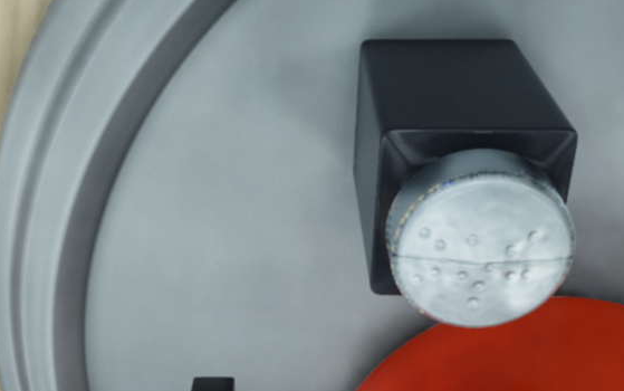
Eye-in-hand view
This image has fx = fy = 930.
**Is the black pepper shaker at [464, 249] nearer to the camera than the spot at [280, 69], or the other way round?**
black pepper shaker at [464, 249]

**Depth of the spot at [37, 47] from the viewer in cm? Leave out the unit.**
20.1

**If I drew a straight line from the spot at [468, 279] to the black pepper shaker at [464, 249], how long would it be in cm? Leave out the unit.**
0.6

